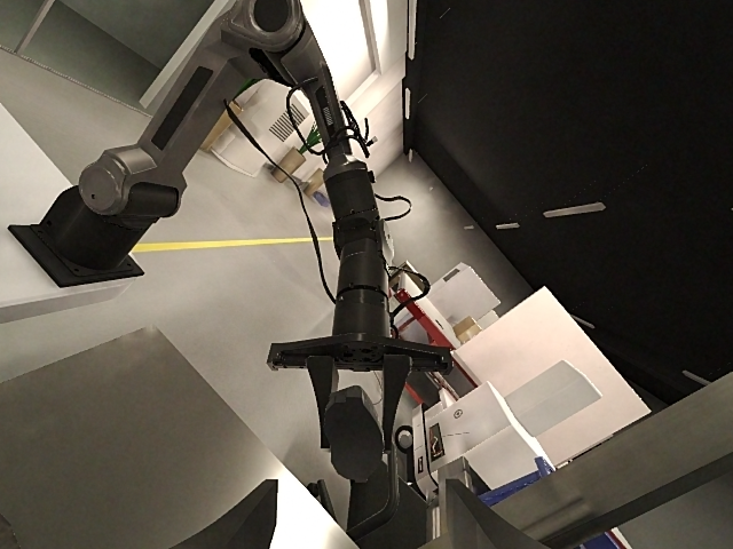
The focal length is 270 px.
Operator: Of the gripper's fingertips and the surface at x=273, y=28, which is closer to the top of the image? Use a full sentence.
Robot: The surface at x=273, y=28 is nearer the top of the image than the gripper's fingertips.
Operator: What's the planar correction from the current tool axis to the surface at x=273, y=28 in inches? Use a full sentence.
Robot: The end effector points straight at the surface at x=273, y=28 after shifting 3.7 inches left and 14.4 inches up.
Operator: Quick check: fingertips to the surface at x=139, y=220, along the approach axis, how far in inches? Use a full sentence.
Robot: Along where the gripper points, the separation between its tips and the surface at x=139, y=220 is 9.5 inches.
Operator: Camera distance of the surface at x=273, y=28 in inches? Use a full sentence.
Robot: In camera coordinates, the surface at x=273, y=28 has a depth of 10.8 inches.
